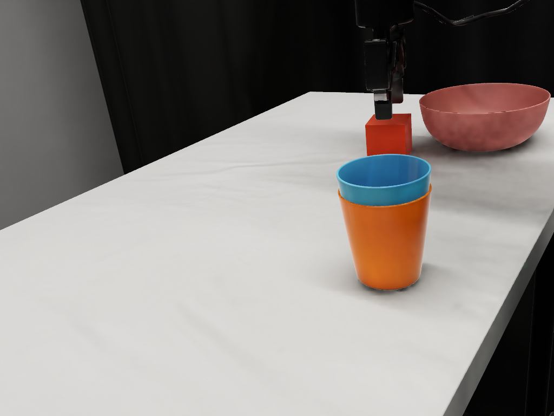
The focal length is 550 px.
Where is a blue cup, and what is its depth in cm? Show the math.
Position in the image: (404, 174)
Edges: (338, 183), (430, 177)
Span in the image = sqrt((430 - 338)^2 + (183 - 177)^2) = 92 px
True span: about 7.3 cm
Depth = focal length * true span / span in the image = 550 * 7.3 / 92 = 43.6 cm
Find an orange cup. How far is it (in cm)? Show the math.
Position in the image: (382, 265)
Edges: (348, 240), (426, 235)
Span in the image = sqrt((426 - 348)^2 + (240 - 235)^2) = 78 px
True span: about 6.4 cm
Depth = focal length * true span / span in the image = 550 * 6.4 / 78 = 45.1 cm
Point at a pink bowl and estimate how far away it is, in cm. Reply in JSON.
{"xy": [460, 114], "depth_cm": 69.9}
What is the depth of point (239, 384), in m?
0.387
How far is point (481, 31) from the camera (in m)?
1.152
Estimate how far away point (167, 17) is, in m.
1.717
